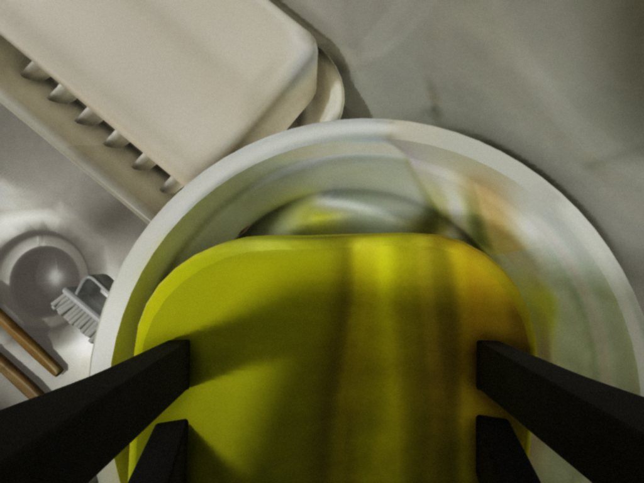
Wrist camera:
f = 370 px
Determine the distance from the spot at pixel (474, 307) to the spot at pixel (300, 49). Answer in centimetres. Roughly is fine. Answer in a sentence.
I get 8cm.

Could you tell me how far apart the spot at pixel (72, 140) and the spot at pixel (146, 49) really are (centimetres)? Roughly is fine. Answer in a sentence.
My estimate is 5cm.

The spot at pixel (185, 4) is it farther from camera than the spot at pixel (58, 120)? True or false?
False

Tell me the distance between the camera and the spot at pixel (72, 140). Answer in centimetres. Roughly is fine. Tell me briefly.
12cm or so.

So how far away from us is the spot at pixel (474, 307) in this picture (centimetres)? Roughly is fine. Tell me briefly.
8cm, roughly.

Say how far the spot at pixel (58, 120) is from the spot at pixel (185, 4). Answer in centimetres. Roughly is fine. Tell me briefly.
Roughly 6cm in a straight line.

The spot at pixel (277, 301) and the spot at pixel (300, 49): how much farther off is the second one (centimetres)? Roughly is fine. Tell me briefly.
Something like 2cm.

